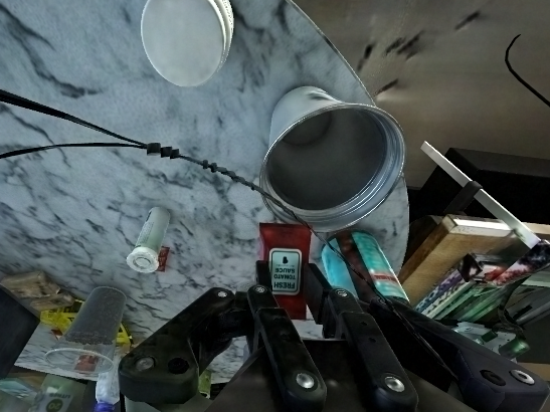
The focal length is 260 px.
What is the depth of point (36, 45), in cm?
22.4
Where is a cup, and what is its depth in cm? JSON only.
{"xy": [351, 167], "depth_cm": 22.4}
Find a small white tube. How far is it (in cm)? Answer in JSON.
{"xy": [155, 221], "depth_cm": 32.4}
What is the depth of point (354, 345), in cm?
8.8
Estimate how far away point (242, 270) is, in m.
0.443
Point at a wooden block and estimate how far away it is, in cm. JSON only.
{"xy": [24, 282], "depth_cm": 43.8}
